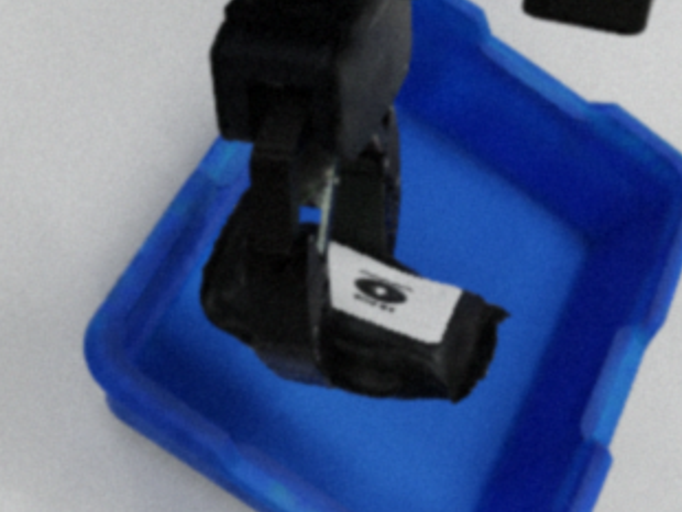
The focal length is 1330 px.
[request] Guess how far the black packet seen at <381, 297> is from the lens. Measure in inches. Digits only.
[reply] 22.3
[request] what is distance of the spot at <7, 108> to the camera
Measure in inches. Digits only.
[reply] 26.9
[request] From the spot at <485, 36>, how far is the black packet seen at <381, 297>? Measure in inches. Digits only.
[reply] 9.2
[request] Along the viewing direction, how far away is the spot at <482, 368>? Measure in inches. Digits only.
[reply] 22.1
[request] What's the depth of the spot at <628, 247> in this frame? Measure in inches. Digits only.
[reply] 29.7
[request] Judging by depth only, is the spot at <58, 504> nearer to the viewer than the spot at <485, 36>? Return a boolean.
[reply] true
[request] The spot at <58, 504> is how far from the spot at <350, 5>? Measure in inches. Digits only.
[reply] 10.6
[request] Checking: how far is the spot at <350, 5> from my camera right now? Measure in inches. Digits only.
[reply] 18.7
